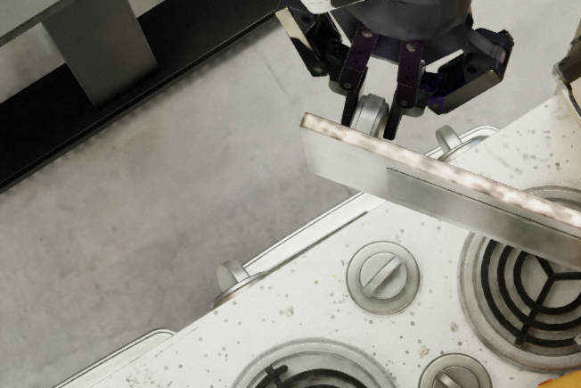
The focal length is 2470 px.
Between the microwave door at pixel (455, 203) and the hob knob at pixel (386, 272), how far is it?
roughly 0.32 m
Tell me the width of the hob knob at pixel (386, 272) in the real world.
roughly 0.03 m
